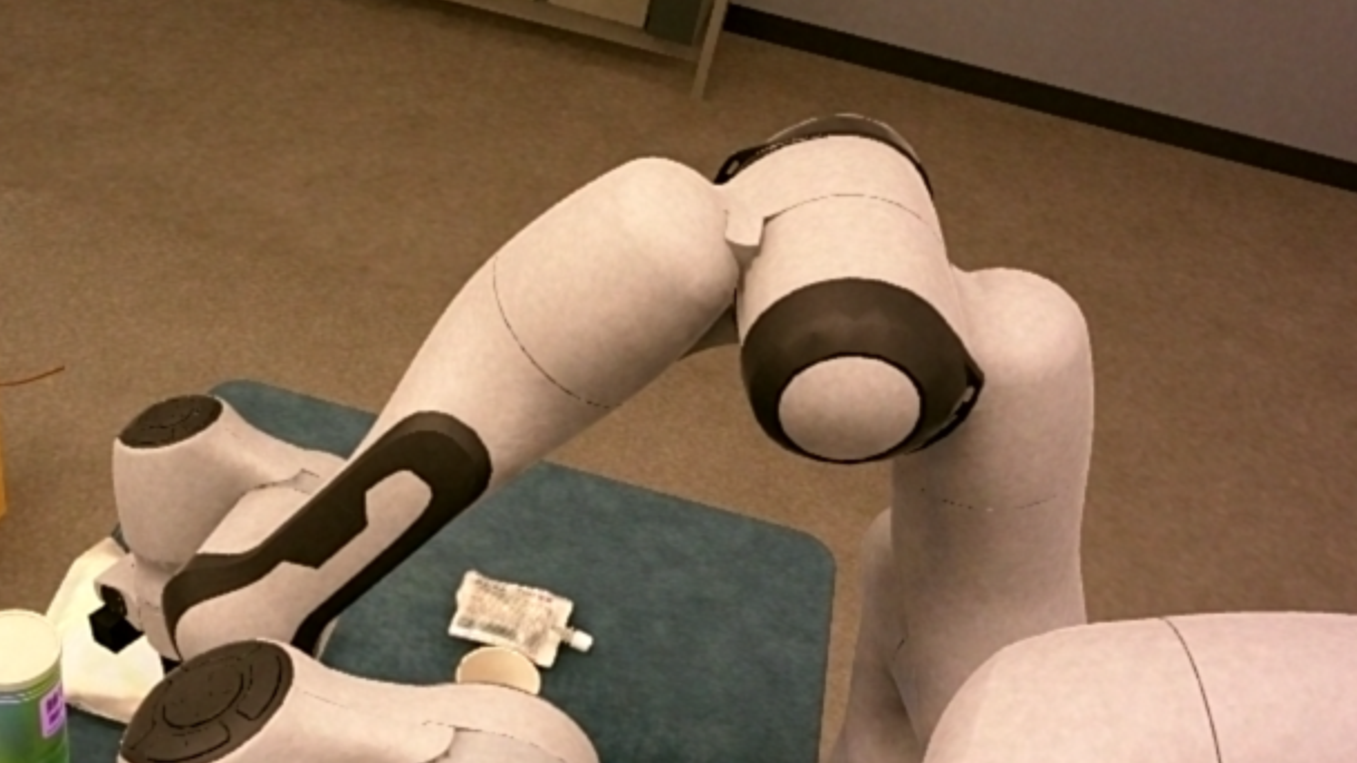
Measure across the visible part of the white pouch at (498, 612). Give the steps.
Actual size ≈ 11.6 cm
Endpoints: (457, 598), (573, 637)
Size in the image = sqrt((573 - 457)^2 + (637 - 598)^2) = 122 px
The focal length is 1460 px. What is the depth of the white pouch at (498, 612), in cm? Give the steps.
Depth = focal length * actual size / size in the image = 1460 * 11.6 / 122 = 138.8 cm
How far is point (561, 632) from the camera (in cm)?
138.1
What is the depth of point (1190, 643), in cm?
49.8
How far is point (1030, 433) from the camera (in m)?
0.773
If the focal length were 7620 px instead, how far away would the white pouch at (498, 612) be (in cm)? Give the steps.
Depth = focal length * actual size / size in the image = 7620 * 11.6 / 122 = 724.5 cm
